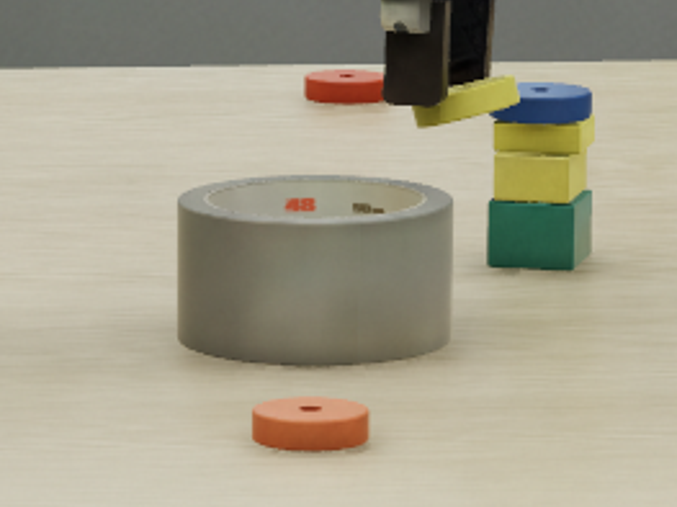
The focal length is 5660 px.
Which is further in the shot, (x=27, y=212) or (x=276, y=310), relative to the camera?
(x=27, y=212)

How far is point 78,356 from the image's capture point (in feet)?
6.175

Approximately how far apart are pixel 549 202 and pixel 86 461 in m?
0.349

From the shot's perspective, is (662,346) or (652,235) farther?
(652,235)

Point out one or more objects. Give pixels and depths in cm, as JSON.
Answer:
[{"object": "yellow ring", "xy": [503, 96], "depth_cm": 190.7}, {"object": "green block", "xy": [508, 238], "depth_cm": 203.6}, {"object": "blue ring", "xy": [570, 106], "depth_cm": 202.7}, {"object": "orange ring", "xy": [320, 420], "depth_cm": 173.8}]

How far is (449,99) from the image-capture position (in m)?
1.903

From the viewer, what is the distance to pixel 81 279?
6.612 feet

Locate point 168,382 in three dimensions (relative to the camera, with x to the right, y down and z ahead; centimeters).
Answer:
(-5.5, 4.2, 184.3)

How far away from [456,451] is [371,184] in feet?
0.694

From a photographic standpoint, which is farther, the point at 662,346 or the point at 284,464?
the point at 662,346

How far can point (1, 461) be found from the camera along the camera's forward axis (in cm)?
172.6

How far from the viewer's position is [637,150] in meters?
2.295

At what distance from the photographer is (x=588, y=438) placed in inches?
69.42

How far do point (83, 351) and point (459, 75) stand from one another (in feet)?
0.540

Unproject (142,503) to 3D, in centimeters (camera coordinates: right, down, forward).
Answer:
(-5.8, 7.4, 167.3)

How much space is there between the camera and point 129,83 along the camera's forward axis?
2457 millimetres

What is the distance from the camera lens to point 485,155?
7.480 feet

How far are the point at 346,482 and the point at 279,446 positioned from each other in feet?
0.151
